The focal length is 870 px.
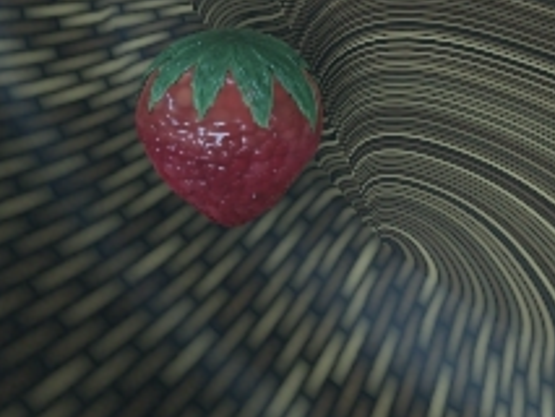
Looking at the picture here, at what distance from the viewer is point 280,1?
172 millimetres

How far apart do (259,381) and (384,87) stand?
6.0 cm

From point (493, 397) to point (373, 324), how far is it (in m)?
0.026

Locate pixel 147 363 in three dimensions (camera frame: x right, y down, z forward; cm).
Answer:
(-2.2, 2.7, 16.8)

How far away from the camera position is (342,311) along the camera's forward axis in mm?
168

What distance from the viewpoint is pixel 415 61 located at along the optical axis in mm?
164

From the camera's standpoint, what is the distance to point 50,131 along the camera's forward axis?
18.4 cm

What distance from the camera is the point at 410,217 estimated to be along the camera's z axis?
16.3 centimetres

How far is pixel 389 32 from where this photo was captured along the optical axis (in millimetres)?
165

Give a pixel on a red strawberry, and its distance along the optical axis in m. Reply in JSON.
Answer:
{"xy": [220, 160], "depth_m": 0.143}

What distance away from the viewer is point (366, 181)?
0.166m

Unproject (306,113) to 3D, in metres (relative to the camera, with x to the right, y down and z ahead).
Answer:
(0.005, -0.016, 0.145)

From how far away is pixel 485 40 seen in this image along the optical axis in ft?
0.523
